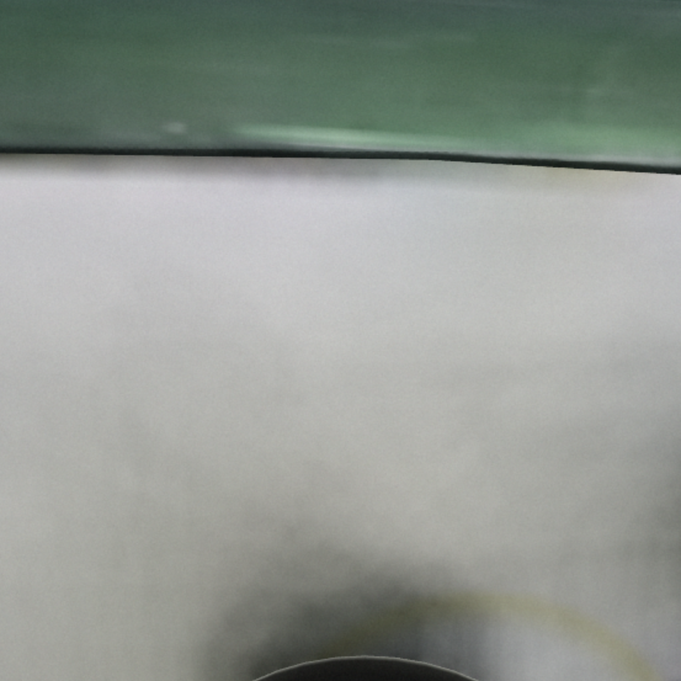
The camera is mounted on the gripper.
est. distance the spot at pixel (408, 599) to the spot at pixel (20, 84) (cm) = 6.9
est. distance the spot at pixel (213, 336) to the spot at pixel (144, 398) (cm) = 1.0
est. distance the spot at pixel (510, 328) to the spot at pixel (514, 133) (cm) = 2.0
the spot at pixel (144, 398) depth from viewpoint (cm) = 10.8
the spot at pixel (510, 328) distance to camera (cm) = 10.5
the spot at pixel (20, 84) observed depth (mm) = 100
